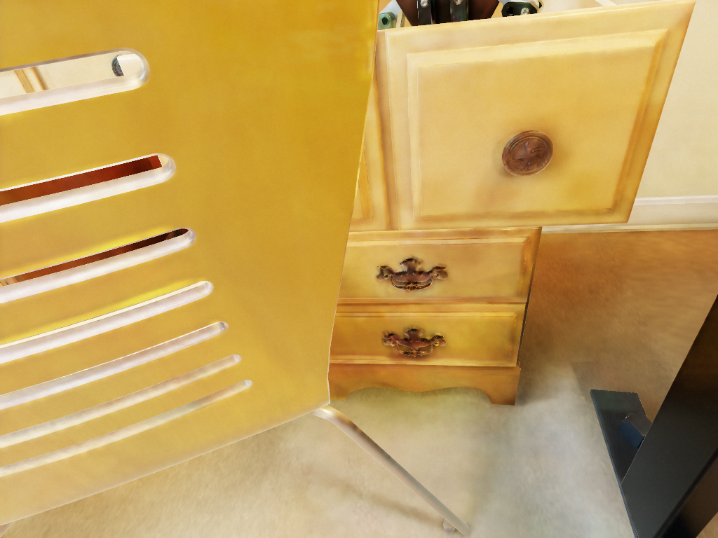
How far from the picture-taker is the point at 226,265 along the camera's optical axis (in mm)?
243

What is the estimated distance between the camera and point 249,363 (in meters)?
0.321

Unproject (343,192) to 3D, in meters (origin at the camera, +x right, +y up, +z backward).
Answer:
(-0.009, 0.043, -0.254)

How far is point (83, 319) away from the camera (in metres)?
0.222

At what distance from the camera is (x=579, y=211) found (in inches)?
13.23

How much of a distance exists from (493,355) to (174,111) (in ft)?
2.358

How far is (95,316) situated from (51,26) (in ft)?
0.447

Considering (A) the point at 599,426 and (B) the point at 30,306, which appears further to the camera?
(A) the point at 599,426

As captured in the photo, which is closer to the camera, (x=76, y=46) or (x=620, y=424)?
(x=76, y=46)

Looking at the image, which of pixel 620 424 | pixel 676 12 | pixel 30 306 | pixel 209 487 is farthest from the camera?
pixel 209 487

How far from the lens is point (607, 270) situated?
116.7cm

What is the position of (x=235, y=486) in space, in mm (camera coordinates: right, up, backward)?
(-229, -403, -832)

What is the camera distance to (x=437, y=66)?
27.9 centimetres

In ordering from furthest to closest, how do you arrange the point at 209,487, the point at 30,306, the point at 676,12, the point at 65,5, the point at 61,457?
1. the point at 209,487
2. the point at 61,457
3. the point at 676,12
4. the point at 30,306
5. the point at 65,5

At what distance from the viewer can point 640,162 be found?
31.1 centimetres

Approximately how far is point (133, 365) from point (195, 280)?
0.239 feet

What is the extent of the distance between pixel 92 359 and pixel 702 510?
0.668 m

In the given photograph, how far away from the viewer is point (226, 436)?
38.0 centimetres

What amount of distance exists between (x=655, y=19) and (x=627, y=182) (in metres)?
0.105

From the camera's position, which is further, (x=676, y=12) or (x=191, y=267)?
(x=676, y=12)

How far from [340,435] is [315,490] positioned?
0.368 ft

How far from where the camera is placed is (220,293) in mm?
257

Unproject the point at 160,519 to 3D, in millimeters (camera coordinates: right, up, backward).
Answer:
(-352, -446, -800)
